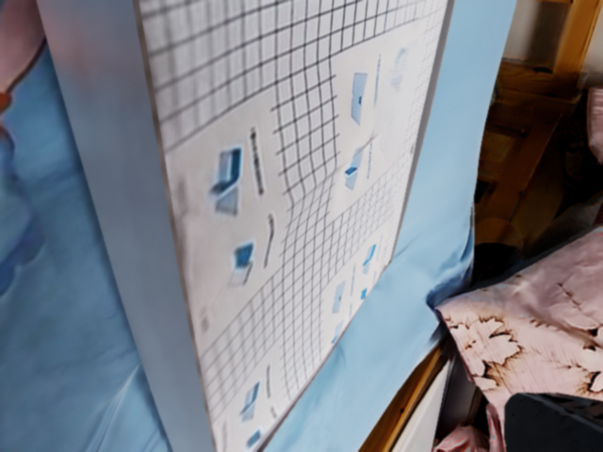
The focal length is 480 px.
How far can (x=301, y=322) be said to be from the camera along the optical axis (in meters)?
0.29

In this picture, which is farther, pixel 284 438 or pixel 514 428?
pixel 284 438

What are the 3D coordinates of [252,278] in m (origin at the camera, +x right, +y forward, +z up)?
(-0.023, 0.221, -0.024)

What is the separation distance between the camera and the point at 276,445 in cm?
39.5

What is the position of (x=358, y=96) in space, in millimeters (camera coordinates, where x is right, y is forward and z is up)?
(30, 251, 67)

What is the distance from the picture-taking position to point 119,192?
15.7 cm

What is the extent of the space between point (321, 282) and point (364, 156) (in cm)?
8.1

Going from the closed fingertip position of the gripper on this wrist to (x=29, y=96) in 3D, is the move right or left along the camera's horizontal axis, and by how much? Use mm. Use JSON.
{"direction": "left", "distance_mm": 75}

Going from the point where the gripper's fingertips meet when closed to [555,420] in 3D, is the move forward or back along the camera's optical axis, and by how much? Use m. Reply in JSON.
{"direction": "back", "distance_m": 0.023}

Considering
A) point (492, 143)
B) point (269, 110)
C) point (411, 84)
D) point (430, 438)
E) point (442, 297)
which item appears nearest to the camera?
point (269, 110)

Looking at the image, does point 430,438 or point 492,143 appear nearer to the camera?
point 430,438

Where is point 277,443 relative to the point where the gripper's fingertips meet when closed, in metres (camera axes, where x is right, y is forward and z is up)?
(-0.012, 0.315, -0.150)

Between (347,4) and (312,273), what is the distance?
0.475 ft

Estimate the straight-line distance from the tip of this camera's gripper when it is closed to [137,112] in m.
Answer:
0.09

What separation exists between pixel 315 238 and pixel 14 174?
155 millimetres

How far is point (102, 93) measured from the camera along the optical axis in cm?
13.5

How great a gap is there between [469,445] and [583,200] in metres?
0.50

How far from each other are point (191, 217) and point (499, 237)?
750mm

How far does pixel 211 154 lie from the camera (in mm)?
170

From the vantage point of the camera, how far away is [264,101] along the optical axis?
0.620 feet

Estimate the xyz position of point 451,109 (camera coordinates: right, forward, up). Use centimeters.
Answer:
(15.1, 48.7, 11.7)

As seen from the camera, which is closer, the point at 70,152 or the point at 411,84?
the point at 70,152

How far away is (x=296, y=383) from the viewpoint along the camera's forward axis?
321 millimetres

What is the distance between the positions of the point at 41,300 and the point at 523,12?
1.26 m

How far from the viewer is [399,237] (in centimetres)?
54.2

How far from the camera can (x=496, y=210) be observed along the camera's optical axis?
2.938 ft

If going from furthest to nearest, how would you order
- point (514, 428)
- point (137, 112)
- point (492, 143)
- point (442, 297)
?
point (492, 143)
point (442, 297)
point (137, 112)
point (514, 428)
